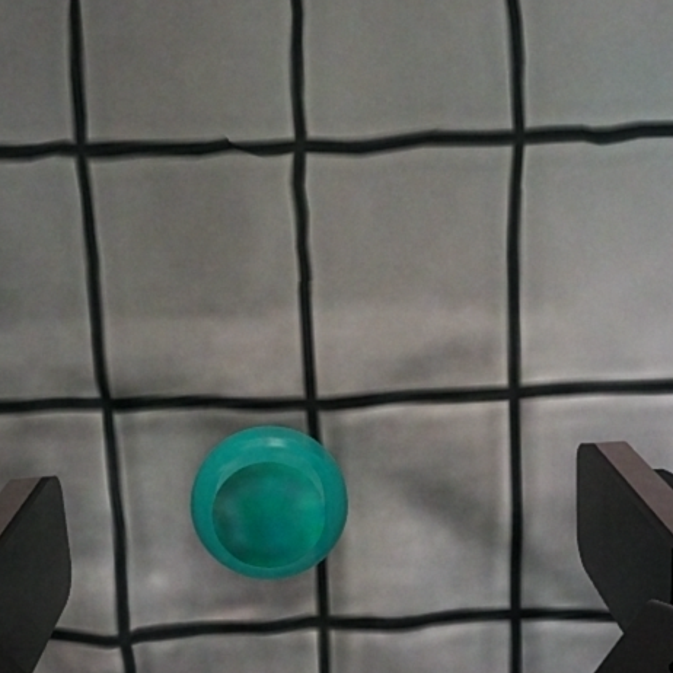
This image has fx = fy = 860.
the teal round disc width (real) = 2.9 cm.
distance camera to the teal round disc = 15.3 cm.
